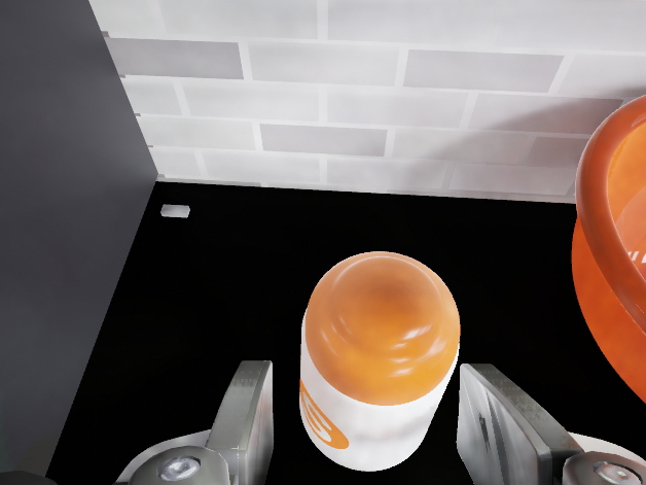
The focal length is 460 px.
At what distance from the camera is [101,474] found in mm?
116

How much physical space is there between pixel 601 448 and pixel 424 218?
0.337 feet

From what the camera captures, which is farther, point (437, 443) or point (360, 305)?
point (437, 443)

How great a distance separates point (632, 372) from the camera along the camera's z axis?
0.100 metres

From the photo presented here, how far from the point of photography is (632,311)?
8.6 cm

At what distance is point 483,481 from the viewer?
8.7 cm

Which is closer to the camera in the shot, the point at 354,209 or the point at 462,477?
the point at 462,477

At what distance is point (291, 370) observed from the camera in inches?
5.21

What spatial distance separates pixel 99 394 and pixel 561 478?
4.57 inches

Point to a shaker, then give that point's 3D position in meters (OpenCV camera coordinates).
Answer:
[403,346], at (0.013, 0.017, 0.074)

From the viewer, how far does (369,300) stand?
77 mm

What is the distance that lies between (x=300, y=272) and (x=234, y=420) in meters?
0.081

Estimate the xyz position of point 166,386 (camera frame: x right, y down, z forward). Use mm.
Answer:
(-44, 41, 130)

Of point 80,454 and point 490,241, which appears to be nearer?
point 80,454

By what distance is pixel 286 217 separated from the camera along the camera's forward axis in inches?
6.54

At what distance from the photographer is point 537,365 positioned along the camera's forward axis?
0.436ft

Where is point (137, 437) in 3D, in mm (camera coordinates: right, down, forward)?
(-49, 52, 122)

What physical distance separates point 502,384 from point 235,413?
5.1cm
